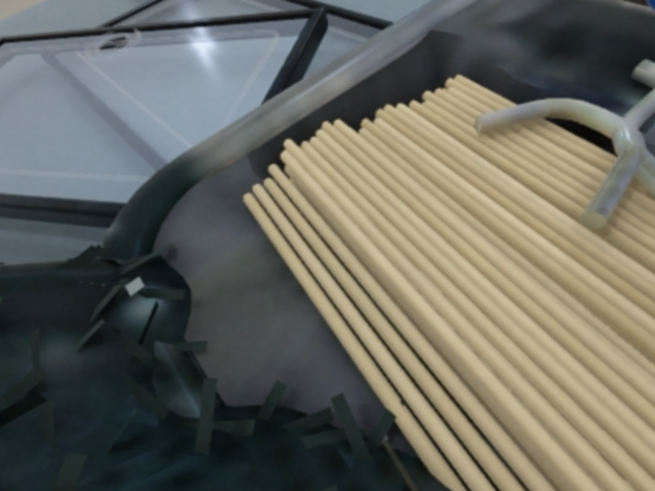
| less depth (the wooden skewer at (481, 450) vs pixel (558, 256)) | the wooden skewer at (481, 450) |
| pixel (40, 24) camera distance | 13.2 inches |
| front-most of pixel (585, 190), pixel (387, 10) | pixel (585, 190) |
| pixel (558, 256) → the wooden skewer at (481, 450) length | 1.6 inches |
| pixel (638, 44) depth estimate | 3.8 inches |
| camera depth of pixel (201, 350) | 2.5 inches |
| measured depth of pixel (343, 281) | 2.6 inches |
